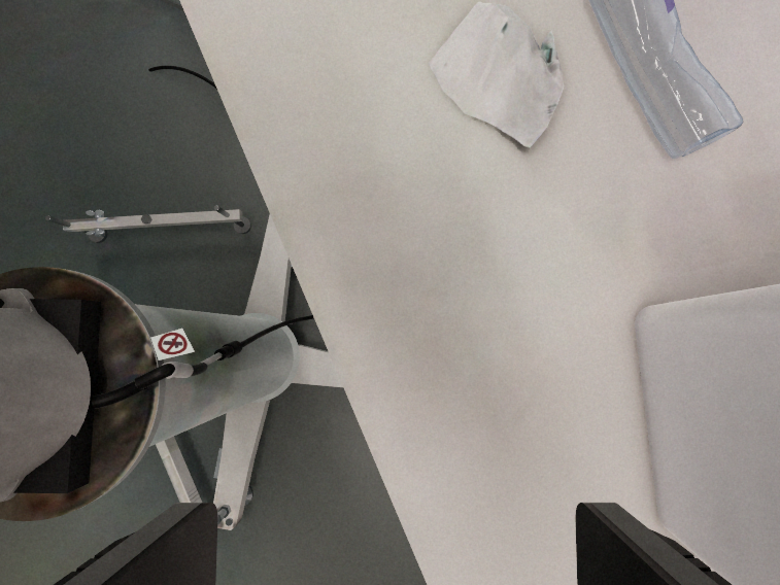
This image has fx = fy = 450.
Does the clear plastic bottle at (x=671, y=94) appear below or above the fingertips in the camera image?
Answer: above
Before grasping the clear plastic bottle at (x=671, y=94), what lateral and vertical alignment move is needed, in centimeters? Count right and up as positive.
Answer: (23.5, 25.4)
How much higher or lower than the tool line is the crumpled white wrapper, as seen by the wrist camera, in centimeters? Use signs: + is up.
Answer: 29.4
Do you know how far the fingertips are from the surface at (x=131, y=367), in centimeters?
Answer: 42.7
